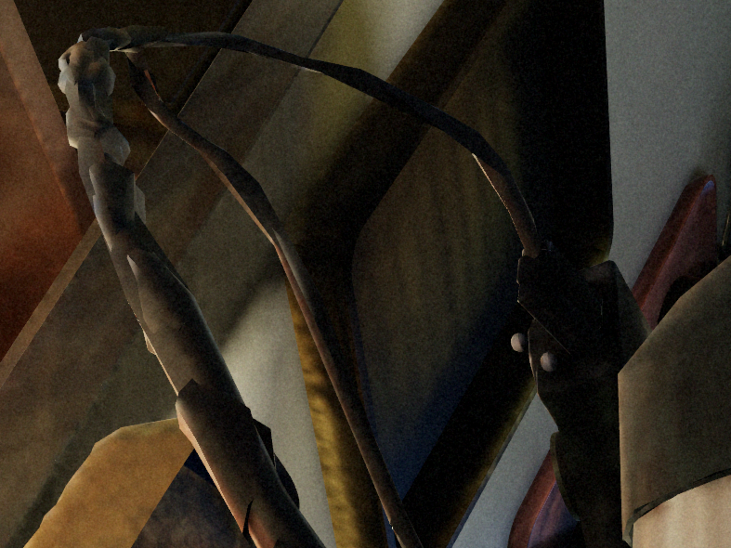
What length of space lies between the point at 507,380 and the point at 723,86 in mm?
436

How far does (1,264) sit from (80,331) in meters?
0.15

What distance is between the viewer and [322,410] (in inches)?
34.56

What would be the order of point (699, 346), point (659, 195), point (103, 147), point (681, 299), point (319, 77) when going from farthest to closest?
1. point (659, 195)
2. point (319, 77)
3. point (681, 299)
4. point (699, 346)
5. point (103, 147)

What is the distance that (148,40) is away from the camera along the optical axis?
388 millimetres

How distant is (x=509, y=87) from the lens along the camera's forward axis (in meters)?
1.02

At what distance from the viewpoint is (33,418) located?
712mm

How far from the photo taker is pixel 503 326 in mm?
1088

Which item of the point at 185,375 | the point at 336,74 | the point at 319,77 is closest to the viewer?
the point at 185,375

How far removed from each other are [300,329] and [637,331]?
1.242ft

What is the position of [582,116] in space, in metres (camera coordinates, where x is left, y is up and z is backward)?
(-0.115, 0.083, -1.071)

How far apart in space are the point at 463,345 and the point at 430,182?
0.12 metres

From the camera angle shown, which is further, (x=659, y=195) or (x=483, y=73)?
(x=659, y=195)

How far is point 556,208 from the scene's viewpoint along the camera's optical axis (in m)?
1.12

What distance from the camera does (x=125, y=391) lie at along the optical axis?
73.1 cm

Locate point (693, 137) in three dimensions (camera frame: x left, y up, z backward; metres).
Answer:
(-0.222, 0.092, -1.370)

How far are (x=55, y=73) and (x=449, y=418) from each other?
1.037 feet

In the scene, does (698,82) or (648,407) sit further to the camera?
(698,82)

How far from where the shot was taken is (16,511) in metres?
0.69

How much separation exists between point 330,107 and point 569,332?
1.287 feet

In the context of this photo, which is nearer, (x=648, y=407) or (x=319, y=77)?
(x=648, y=407)

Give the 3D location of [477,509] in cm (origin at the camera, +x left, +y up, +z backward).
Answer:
(-6.3, -13.1, -112.4)

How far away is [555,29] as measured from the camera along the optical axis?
1039 millimetres
